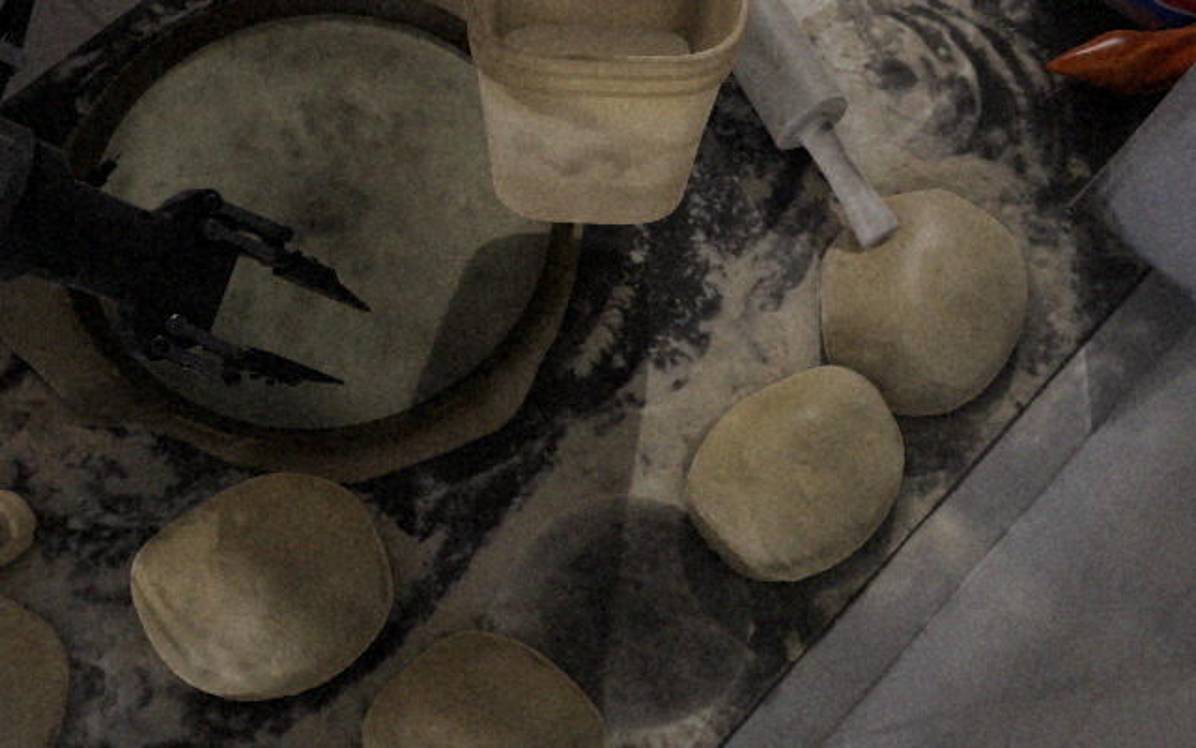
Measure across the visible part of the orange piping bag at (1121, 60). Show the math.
Actual size ≈ 5.4 cm
Edges: (1119, 30), (1125, 93)
Size in pixels = sqrt((1125 - 1119)^2 + (93 - 30)^2) = 63 px
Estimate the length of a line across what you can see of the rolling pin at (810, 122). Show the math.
Actual size ≈ 6.7 cm
Edges: (775, 143), (847, 101)
Size in pixels = sqrt((847 - 775)^2 + (143 - 101)^2) = 83 px
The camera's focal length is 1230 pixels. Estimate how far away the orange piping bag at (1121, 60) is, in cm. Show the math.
Depth = focal length * actual size / size in pixels = 1230 * 5.4 / 63 = 105.4 cm
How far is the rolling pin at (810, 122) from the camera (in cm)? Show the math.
Depth = focal length * actual size / size in pixels = 1230 * 6.7 / 83 = 99.3 cm
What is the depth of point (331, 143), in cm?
103.0
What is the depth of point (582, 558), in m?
0.93
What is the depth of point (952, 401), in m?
0.95
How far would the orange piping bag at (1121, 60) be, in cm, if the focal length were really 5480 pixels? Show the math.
Depth = focal length * actual size / size in pixels = 5480 * 5.4 / 63 = 469.7 cm
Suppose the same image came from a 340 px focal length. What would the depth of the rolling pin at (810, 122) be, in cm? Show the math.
Depth = focal length * actual size / size in pixels = 340 * 6.7 / 83 = 27.4 cm
